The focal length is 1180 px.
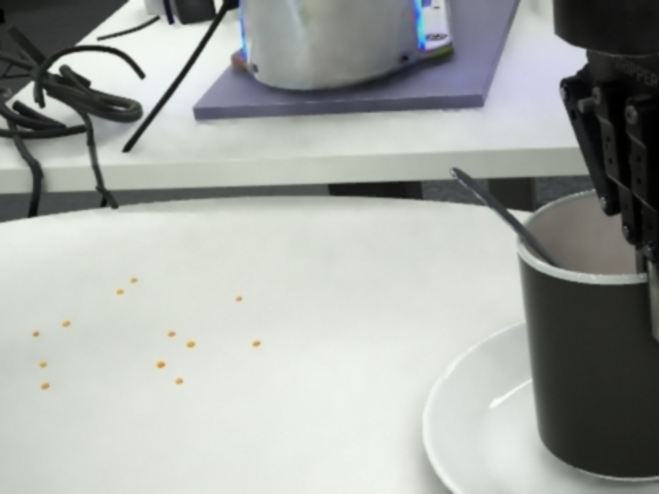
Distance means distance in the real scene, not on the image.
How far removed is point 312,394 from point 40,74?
1.351 ft

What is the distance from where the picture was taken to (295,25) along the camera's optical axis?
0.90 metres

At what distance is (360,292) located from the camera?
2.351 ft

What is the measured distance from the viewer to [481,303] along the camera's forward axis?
0.68 meters

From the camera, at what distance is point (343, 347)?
665 mm

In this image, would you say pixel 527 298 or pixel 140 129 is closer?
pixel 527 298

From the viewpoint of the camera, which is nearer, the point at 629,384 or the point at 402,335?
the point at 629,384

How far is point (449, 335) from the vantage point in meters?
0.66

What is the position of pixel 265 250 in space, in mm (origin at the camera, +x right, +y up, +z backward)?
(-42, -2, -786)

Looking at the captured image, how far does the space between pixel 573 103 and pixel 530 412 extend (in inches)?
6.79

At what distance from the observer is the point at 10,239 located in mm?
865

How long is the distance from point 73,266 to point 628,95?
1.568 ft

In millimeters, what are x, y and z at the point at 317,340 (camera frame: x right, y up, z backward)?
(-7, -54, -676)

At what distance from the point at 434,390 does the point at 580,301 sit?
0.13 m

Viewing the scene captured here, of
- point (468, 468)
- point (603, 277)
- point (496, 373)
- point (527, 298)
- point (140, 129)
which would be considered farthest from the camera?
point (140, 129)

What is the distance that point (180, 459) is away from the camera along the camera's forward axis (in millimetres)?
597

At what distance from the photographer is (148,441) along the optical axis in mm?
615
